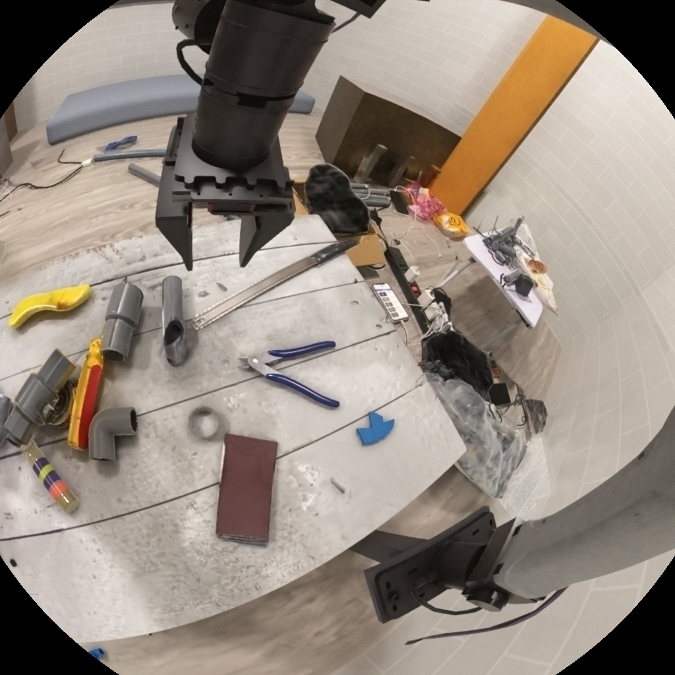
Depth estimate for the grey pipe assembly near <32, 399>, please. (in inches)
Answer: 5.5 in
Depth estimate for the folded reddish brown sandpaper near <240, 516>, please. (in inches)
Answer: 8.4 in
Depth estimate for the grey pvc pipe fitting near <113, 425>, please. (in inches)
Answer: 7.5 in
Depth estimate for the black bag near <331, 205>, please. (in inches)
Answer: 32.1 in
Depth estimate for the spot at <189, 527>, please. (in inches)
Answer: 7.7 in
